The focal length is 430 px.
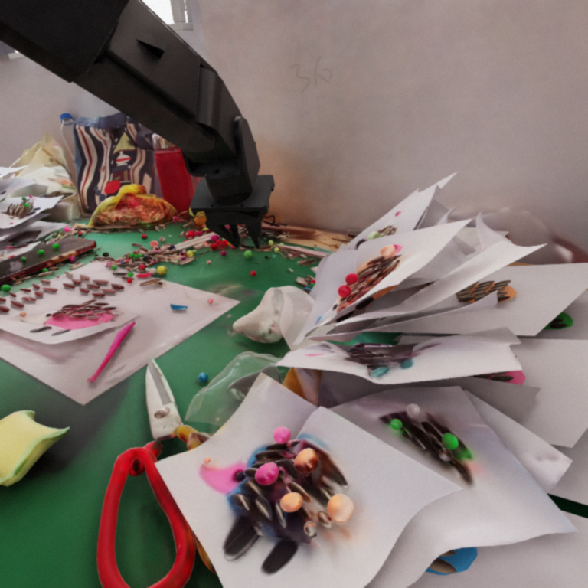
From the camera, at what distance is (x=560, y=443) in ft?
0.88

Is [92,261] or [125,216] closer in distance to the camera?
[92,261]

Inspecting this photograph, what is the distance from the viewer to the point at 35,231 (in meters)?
0.80

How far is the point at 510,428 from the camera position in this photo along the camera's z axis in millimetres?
269

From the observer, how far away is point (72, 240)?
73.7cm

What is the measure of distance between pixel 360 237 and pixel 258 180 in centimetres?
19.1

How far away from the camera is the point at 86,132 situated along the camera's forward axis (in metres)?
0.91

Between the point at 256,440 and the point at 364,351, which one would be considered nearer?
the point at 256,440

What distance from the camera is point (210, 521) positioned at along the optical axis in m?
0.24

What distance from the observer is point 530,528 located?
21.0 cm

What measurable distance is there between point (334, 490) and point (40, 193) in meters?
0.95

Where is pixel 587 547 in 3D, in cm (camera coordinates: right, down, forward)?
(15.6, 13.5, 23.0)

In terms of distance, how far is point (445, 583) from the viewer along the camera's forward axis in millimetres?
220

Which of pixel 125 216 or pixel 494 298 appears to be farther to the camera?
pixel 125 216

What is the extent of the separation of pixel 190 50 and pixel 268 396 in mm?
321

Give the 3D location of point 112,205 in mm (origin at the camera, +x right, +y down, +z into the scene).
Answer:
(-350, -170, 836)

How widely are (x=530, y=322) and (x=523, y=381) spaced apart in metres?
0.07
